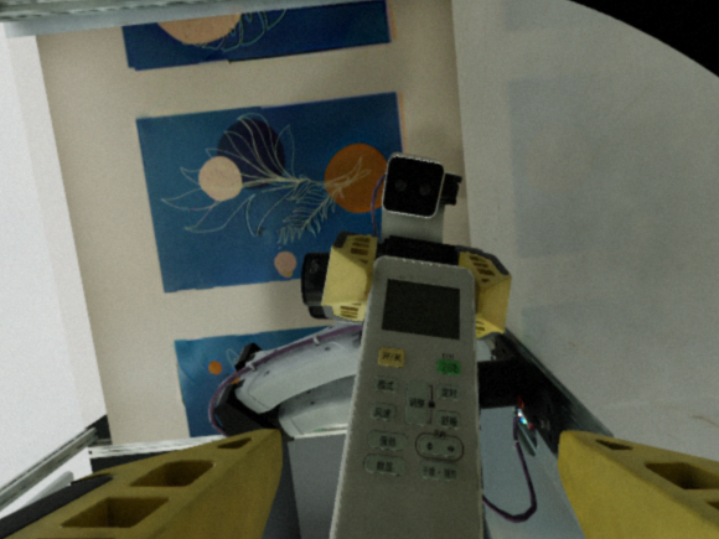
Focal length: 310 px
<question>Looking at the image, is the surface at (373,507) situated on the gripper's left or right?</question>
<answer>left</answer>
<question>For the white remote control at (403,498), what's the left/right correction for the gripper (millimetres)?</question>
<answer>left: 3</answer>
<question>State the lateral offset of the surface at (580,77) with respect to the gripper tips. (Unit: millimetres)</question>
<answer>right: 144</answer>
<question>How far apart sideways are the gripper tips and the surface at (546,430), and in what direction (millimetres)?</question>
<answer>right: 171</answer>
<question>What's the approach distance from the fingertips to the surface at (373,507) (millimetres)?</question>
<answer>17</answer>
<question>Up or down, in the image from the gripper's camera, to point the fingers at the white remote control?</question>
<answer>down</answer>
<question>if the hand moves 400 millimeters straight ahead, does it still fall short of the surface at (546,430)</question>
<answer>no</answer>
